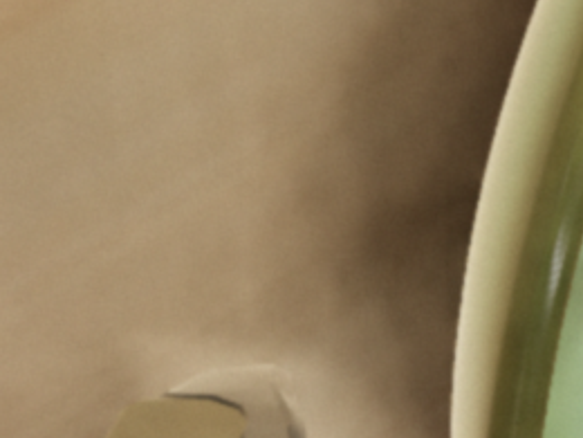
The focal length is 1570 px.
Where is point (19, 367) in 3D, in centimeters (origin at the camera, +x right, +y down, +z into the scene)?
(-2.5, 1.3, 14.5)

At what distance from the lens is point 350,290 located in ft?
0.546

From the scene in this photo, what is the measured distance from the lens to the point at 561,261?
0.397 ft

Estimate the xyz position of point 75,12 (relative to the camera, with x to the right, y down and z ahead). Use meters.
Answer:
(-0.018, -0.018, 0.136)

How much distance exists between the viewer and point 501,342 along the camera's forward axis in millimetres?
125

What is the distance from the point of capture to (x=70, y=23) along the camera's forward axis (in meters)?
0.136

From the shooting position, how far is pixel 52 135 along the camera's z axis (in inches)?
5.47

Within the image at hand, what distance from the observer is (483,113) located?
169 mm

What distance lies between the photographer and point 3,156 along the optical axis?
0.137 metres

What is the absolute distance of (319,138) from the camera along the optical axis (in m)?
0.157

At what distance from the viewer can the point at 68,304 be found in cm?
14.6

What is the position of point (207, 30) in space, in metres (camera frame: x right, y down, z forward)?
(-0.008, -0.017, 0.145)
